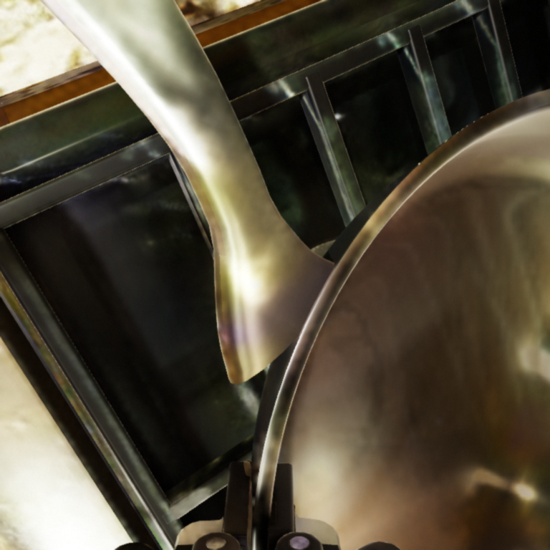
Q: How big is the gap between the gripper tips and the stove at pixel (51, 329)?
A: around 9.3 cm
